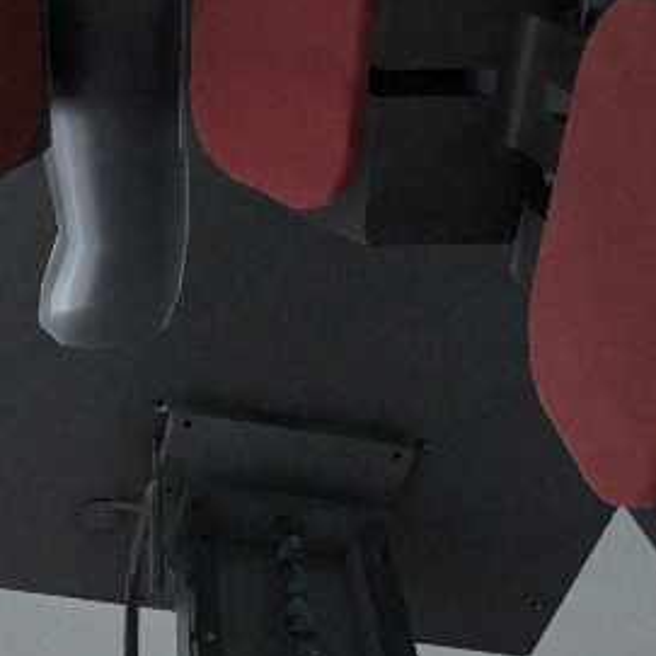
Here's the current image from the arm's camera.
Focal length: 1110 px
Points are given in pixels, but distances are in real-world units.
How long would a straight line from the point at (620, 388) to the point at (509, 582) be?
836 mm
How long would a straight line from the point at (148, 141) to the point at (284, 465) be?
622 mm
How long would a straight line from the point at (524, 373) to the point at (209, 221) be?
244 mm
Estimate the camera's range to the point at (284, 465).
775 mm
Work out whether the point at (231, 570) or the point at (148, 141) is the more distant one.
the point at (231, 570)
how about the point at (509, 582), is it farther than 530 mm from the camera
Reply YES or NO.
YES
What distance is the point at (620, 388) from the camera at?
84 mm
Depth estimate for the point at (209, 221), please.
680 mm
